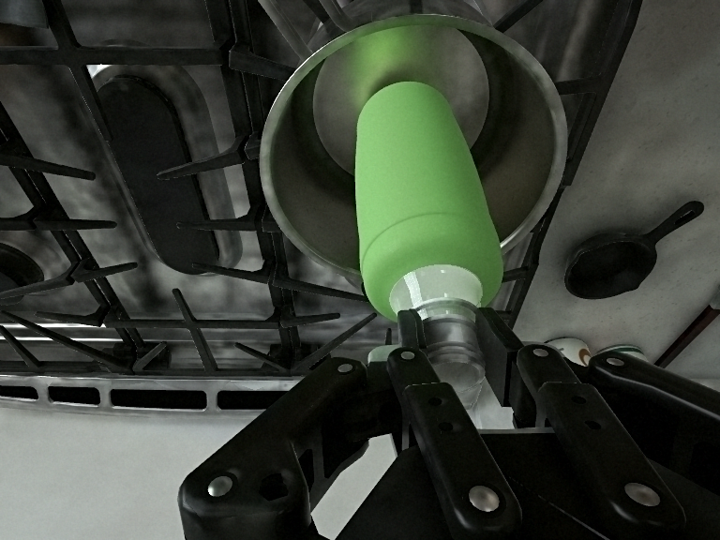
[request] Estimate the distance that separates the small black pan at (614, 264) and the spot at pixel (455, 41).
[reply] 34.3 centimeters
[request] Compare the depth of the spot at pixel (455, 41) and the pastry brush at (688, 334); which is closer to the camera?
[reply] the spot at pixel (455, 41)
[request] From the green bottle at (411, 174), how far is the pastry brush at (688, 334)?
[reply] 57.4 centimeters
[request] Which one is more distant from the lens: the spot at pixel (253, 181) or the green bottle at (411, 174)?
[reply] the spot at pixel (253, 181)
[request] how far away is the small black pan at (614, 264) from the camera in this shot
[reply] 48.7 centimeters
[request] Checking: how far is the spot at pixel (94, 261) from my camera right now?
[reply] 47.1 centimeters
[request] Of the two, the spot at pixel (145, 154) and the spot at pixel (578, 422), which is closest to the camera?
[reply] the spot at pixel (578, 422)
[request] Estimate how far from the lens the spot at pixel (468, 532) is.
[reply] 6.4 centimeters
